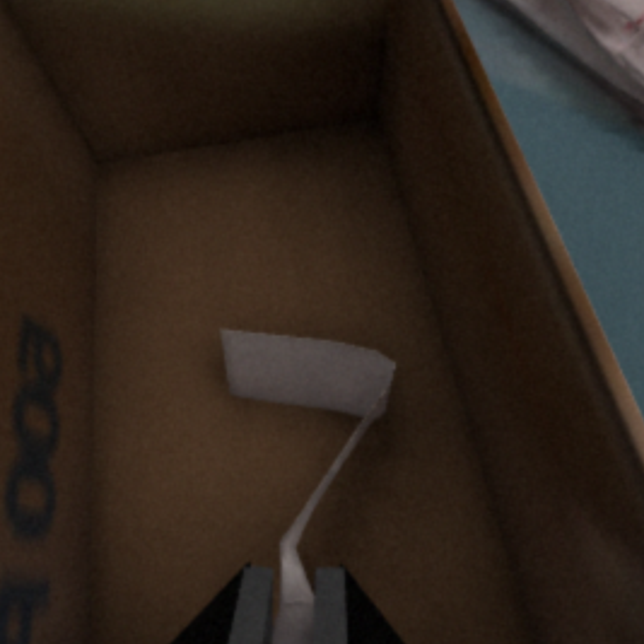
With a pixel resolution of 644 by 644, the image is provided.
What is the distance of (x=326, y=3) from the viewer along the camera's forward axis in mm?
183

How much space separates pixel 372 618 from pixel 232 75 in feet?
0.568

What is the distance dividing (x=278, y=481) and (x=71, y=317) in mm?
88

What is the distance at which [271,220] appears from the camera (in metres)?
0.243

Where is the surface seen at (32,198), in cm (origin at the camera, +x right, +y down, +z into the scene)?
(-9.1, -4.0, 18.1)

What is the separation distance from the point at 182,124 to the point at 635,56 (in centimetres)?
19.6

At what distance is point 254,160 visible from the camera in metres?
0.251

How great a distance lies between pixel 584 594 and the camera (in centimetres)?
15.4

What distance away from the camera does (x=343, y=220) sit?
24.2cm

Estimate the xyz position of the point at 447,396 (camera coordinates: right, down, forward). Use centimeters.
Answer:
(4.4, 2.1, 22.4)

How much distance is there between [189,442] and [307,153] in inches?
4.81

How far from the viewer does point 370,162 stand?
0.818 feet

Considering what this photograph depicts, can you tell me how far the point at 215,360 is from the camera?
229 millimetres

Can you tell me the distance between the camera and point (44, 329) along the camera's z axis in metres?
0.186

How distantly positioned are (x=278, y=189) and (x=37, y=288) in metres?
0.104

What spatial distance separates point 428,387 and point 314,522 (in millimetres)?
57

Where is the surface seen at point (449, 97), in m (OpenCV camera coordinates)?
(0.035, -0.063, 0.153)

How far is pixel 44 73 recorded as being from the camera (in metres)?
0.194
